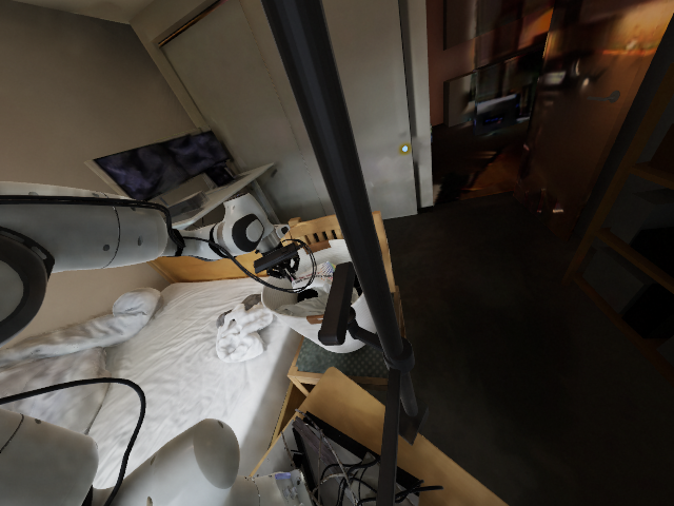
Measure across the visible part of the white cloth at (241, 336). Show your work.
Real size ~ 27.9 cm
Edge pixels: (234, 362), (251, 307)
Size in the image = sqrt((251 - 234)**2 + (362 - 307)**2) = 58 px
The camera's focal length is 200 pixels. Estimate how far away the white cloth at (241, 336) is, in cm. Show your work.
Depth = focal length * real size / size in the image = 200 * 27.9 / 58 = 96.2 cm
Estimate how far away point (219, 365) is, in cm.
96.8
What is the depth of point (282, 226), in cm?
66.1
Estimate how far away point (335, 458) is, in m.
0.489
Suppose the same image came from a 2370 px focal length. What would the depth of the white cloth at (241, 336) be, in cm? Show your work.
Depth = focal length * real size / size in the image = 2370 * 27.9 / 58 = 1140.1 cm
